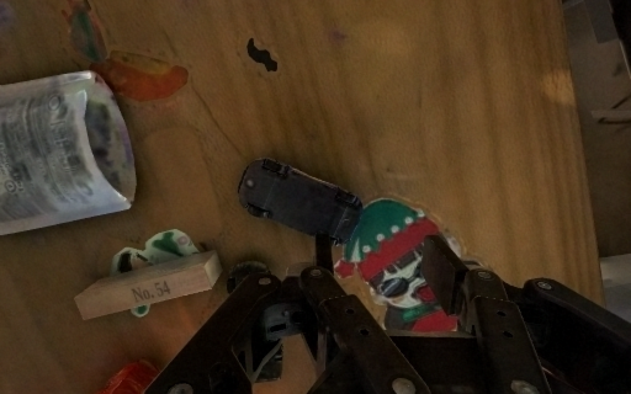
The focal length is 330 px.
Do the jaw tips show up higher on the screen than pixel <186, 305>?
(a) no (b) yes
(b) yes
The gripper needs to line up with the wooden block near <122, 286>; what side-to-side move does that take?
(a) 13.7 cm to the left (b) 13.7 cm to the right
(a) 13.7 cm to the left
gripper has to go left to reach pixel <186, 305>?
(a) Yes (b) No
(a) Yes
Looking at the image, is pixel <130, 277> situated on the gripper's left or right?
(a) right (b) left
(b) left
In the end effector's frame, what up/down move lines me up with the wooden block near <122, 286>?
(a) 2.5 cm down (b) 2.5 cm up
(a) 2.5 cm down
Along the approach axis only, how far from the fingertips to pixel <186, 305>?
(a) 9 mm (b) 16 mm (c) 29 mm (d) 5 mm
(c) 29 mm
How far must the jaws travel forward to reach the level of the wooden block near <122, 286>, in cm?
0.7 cm
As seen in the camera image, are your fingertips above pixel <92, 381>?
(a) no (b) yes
(b) yes
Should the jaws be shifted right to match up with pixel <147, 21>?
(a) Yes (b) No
(b) No
